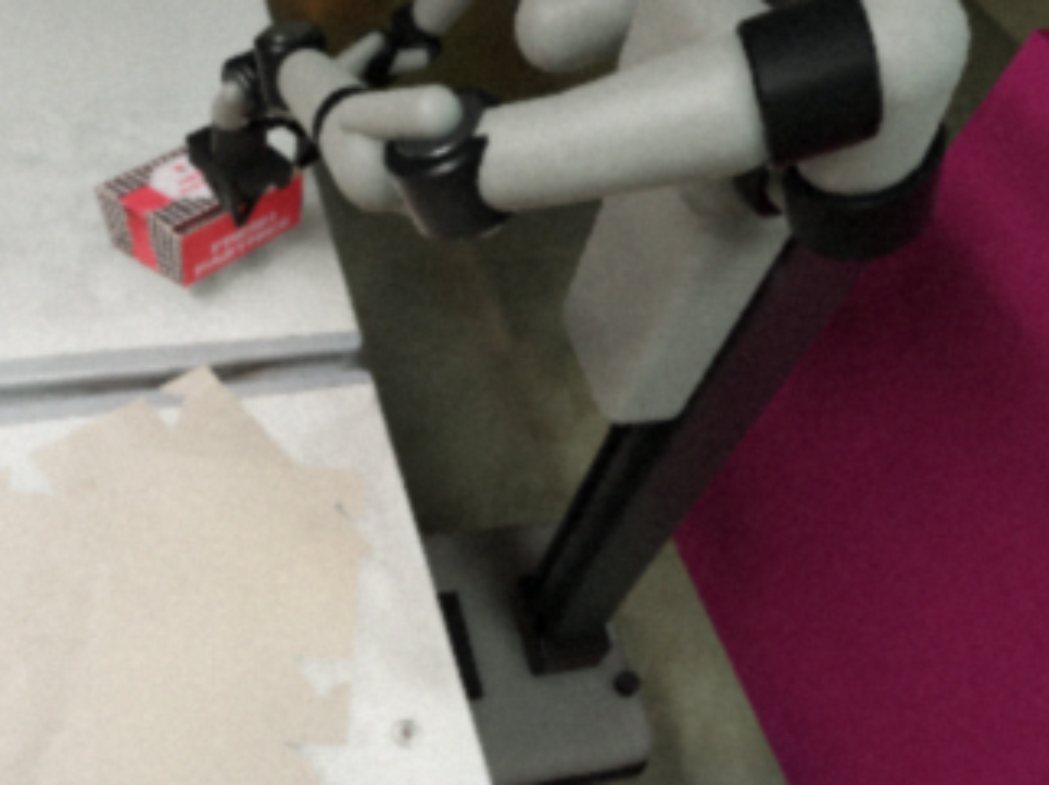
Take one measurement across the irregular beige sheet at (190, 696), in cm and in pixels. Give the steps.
Actual span: about 29.4 cm
Edges: (6, 680), (348, 711)
Span in pixels = sqrt((348 - 6)^2 + (711 - 680)^2) = 343 px
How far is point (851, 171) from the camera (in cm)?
54.6
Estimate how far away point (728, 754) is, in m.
1.735
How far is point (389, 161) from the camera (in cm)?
60.4
